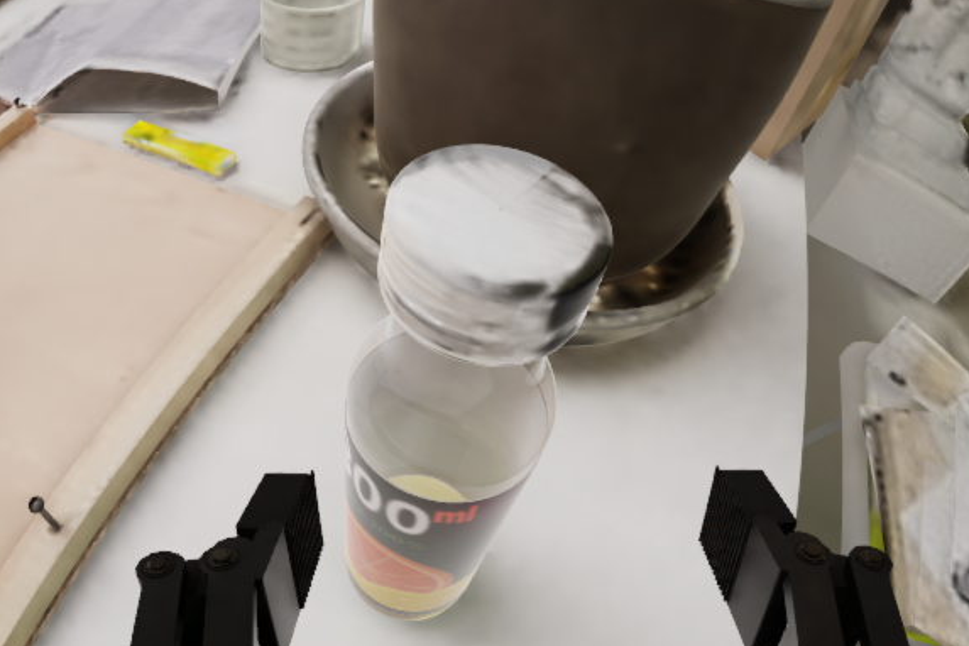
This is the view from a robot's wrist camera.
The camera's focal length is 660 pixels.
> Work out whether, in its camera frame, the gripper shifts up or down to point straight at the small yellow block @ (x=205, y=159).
up
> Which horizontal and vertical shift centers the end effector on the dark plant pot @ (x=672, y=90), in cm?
right: 6.9 / up: 7.6
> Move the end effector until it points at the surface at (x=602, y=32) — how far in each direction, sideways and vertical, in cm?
right: 3.8 / up: 9.6
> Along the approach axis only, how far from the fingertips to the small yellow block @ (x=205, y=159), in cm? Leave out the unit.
30.3
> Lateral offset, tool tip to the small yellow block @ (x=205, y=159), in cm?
left: 18.2
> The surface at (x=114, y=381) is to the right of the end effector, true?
no
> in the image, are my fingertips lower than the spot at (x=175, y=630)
no
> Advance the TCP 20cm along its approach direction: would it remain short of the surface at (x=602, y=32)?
no
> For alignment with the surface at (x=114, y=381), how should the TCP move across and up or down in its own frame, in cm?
left: 18.5 / down: 4.7
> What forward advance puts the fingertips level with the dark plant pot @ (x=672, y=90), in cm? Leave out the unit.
16.6
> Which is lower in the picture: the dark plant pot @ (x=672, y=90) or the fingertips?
the fingertips
